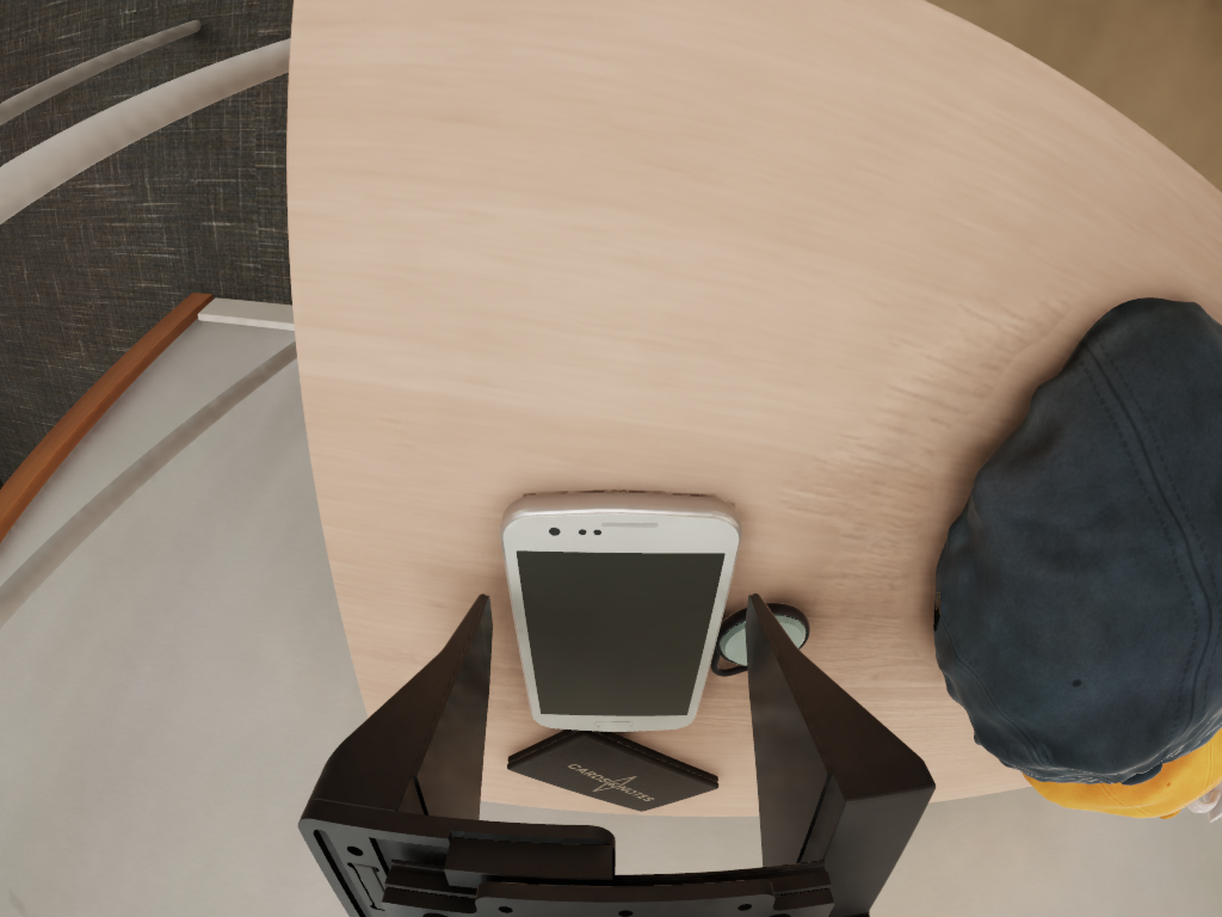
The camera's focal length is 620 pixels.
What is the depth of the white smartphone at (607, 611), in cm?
19.3
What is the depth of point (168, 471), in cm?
55.7
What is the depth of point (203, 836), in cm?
31.1
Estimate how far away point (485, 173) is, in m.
0.114
